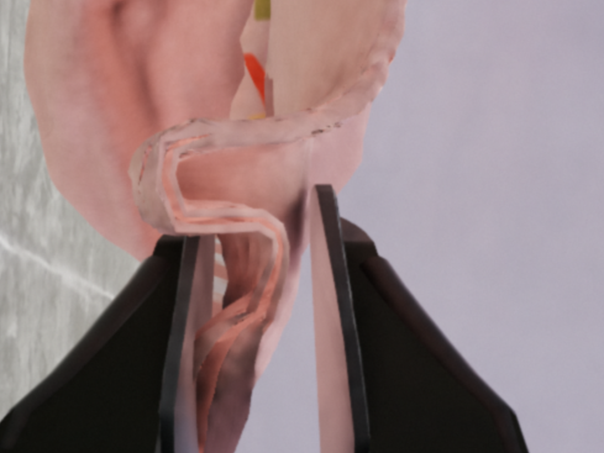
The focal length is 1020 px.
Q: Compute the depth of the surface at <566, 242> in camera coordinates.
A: I'd say 21.2 in.
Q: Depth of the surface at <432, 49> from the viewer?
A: Approximately 22.2 in.
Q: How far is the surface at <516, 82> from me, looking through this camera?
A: Somewhere near 21.6 in.
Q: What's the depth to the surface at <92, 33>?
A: It's about 9.9 in away.
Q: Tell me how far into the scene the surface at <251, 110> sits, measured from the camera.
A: It's 9.1 in away.
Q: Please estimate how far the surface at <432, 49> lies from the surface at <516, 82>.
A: The distance is about 1.9 in.
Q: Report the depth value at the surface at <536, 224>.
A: It's 21.4 in away.
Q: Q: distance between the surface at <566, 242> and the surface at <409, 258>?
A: That's roughly 3.3 in.
